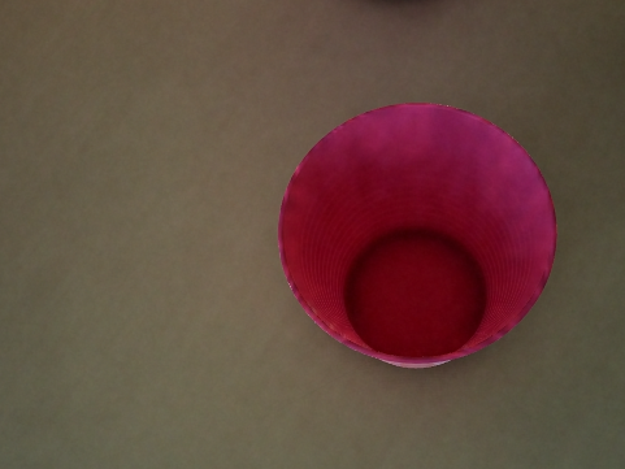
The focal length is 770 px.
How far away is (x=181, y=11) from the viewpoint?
349 millimetres

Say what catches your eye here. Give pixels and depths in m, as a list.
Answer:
- pinkish-red plastic cup (463, 243): 0.290 m

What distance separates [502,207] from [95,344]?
0.165m

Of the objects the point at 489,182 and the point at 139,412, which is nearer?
the point at 489,182

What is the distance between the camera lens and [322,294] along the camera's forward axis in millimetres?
252

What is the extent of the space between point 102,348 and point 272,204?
8.9 centimetres

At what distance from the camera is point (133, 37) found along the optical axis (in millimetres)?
348

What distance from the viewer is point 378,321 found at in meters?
0.289

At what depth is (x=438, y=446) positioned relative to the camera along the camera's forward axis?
27.6 cm

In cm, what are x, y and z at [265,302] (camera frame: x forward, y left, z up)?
(30.1, 1.8, -2.6)

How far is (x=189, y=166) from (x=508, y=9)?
14.9 centimetres

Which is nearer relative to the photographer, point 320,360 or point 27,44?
point 320,360

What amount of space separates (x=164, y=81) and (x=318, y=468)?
176mm

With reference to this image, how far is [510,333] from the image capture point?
0.285m

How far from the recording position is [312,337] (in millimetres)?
294

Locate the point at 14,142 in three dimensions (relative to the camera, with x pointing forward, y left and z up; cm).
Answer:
(33.8, 13.2, 4.1)

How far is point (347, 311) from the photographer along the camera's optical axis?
0.950ft

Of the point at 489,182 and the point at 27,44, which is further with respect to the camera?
the point at 27,44
